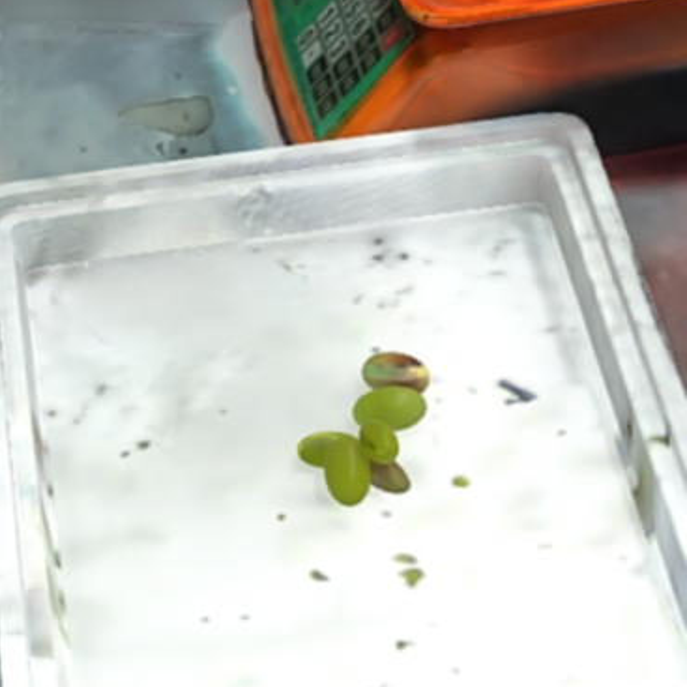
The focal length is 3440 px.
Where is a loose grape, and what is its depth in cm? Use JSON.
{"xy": [347, 483], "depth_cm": 146.9}
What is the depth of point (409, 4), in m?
1.59
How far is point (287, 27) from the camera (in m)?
1.75
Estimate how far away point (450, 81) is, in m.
1.64
